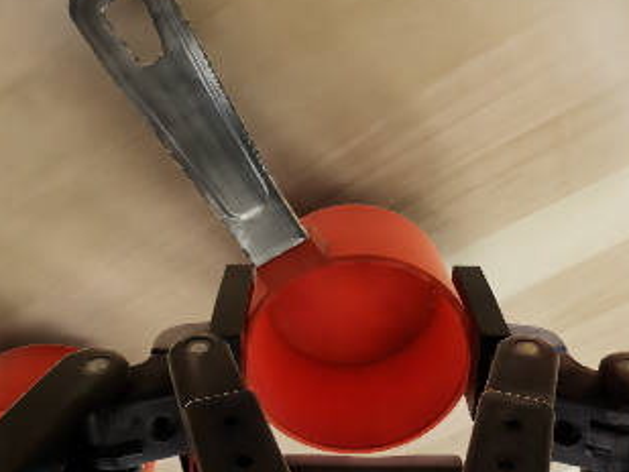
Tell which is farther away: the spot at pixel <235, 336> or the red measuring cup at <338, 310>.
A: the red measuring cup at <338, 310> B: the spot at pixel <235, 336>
A
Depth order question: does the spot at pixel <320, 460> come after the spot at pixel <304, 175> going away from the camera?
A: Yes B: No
B
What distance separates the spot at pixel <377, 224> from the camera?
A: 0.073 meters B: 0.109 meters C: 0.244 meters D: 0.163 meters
D
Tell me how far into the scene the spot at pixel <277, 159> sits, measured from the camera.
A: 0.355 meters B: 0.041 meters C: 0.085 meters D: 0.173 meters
D
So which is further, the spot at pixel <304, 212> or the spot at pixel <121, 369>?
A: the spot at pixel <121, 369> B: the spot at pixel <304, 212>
B
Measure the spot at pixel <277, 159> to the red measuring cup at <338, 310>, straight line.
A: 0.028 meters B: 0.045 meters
B
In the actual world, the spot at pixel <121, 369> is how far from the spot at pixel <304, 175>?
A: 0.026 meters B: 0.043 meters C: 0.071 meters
C
